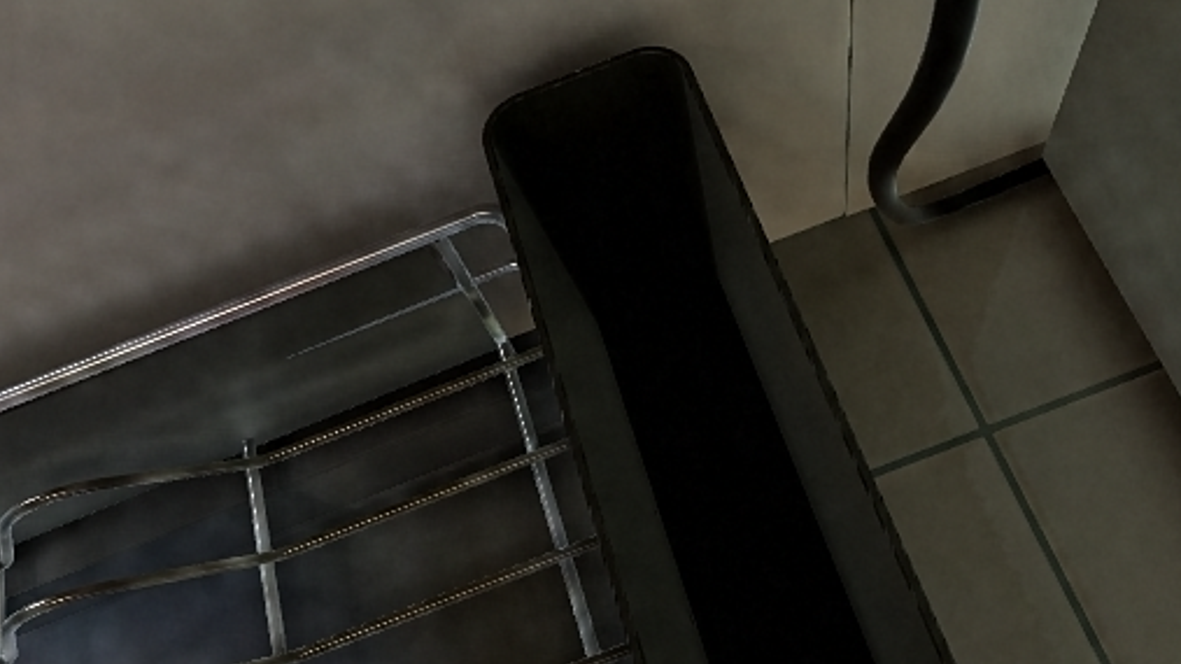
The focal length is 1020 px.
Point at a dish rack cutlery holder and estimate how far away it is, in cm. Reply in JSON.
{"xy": [602, 266], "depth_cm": 31.6}
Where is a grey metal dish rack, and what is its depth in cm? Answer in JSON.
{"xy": [420, 327], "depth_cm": 30.5}
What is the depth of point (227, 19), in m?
0.208
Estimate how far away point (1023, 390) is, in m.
0.344
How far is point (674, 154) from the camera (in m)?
0.277
